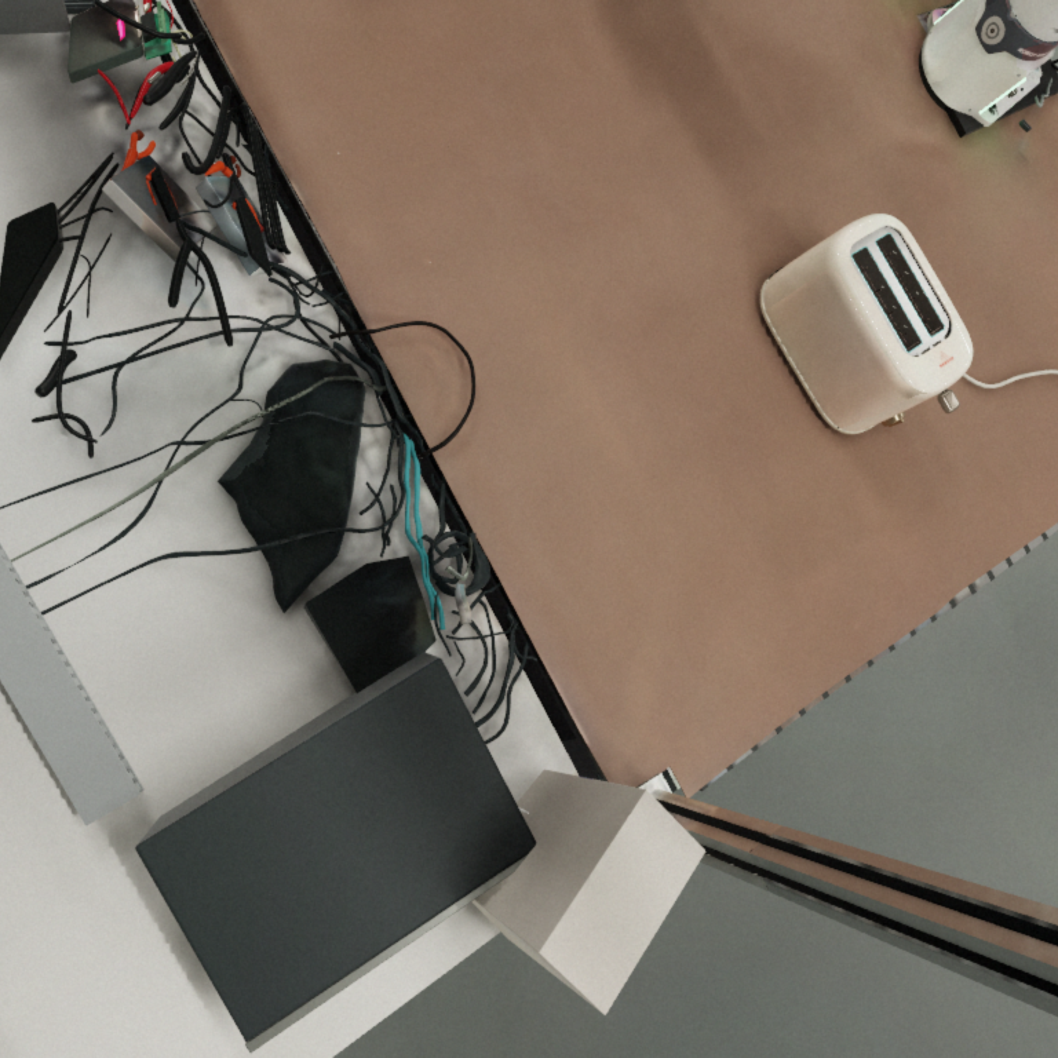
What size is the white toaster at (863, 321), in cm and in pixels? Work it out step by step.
True size ≈ 21.9 cm
Edge pixels: (818, 244), (913, 406)
Size in the image = √((913 − 818)² + (406 − 244)²) = 188 px
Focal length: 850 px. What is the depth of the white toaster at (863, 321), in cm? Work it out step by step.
Depth = focal length × true size / size in the image = 850 × 21.9 / 188 = 99.0 cm
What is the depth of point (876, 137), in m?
1.225
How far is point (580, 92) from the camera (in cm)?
107.5
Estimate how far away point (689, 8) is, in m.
1.151
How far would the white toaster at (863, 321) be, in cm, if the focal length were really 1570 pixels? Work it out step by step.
Depth = focal length × true size / size in the image = 1570 × 21.9 / 188 = 182.9 cm
